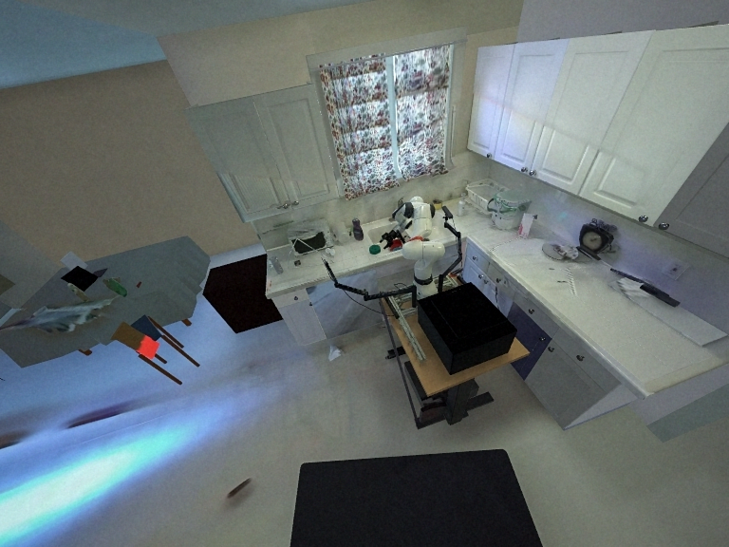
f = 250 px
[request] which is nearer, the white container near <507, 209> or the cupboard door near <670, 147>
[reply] the cupboard door
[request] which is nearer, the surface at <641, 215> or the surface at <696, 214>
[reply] the surface at <696, 214>
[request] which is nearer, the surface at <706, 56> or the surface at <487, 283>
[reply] the surface at <706, 56>
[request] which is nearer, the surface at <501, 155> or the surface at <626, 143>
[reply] the surface at <626, 143>
